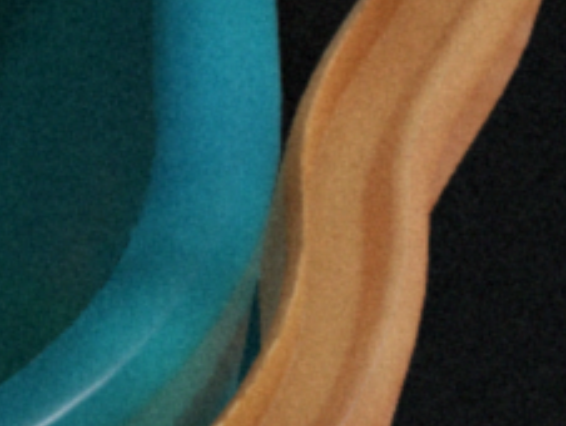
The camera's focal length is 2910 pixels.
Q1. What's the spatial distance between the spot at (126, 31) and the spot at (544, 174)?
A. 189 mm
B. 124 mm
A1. A

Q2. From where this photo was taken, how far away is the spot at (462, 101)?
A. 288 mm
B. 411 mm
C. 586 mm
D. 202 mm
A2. D

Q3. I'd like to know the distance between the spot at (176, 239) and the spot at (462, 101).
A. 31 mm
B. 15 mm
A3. A

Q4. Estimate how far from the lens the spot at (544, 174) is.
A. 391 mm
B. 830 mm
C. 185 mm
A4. A

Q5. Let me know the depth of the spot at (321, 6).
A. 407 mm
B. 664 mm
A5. A

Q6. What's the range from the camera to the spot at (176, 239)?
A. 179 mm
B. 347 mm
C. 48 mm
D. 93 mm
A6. A

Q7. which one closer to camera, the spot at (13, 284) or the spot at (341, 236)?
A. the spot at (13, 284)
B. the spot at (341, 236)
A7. B

